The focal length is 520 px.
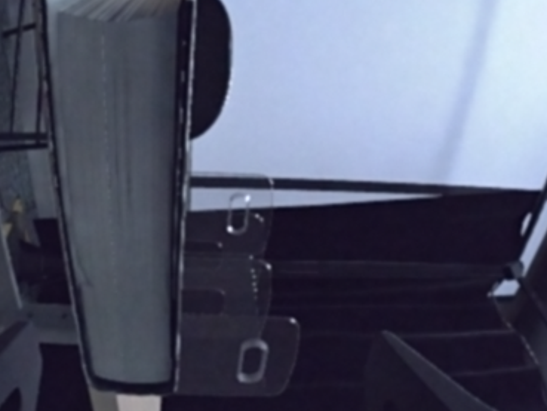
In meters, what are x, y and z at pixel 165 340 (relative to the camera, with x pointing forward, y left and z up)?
(0.183, 0.040, -0.050)

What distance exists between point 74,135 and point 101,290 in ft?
0.19

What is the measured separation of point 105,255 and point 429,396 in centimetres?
11.6

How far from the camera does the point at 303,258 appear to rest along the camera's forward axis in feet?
6.80

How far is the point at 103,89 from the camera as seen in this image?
0.442 feet

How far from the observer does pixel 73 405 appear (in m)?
1.62

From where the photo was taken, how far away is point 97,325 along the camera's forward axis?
0.578 feet

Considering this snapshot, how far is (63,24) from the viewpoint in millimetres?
124

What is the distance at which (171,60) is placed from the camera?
13.3cm

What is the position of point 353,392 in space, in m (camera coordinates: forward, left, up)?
(1.803, -0.307, -0.682)

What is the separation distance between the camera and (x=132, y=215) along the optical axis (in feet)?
0.51

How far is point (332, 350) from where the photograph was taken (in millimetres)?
1964
